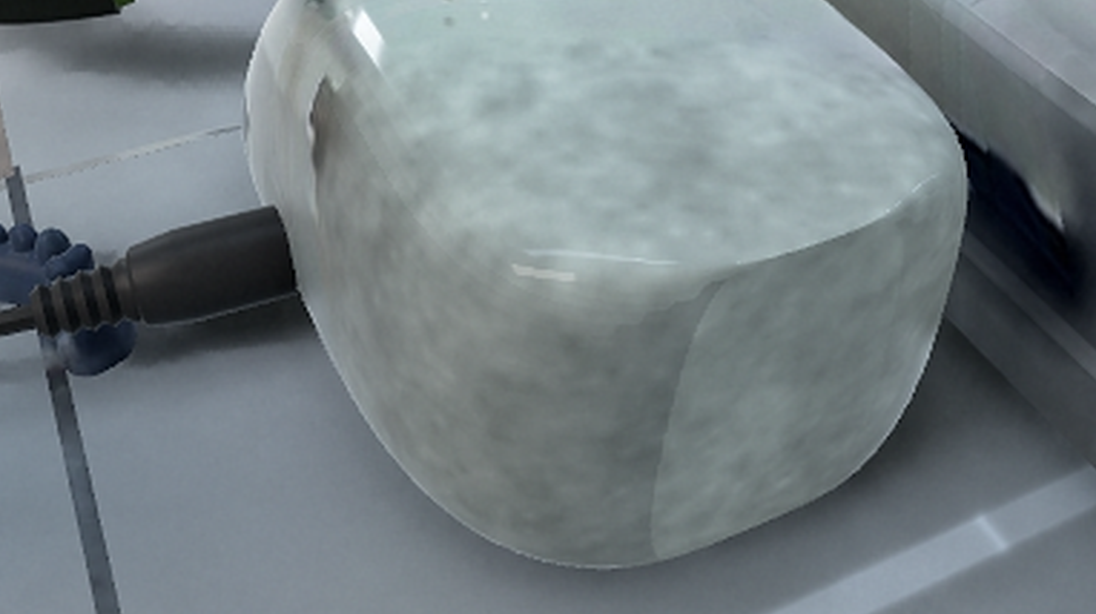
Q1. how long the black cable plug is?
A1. I'd say 4.3 centimeters.

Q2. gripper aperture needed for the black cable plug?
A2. About 1.5 centimeters across.

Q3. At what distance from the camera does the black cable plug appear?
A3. It's 20.7 centimeters away.

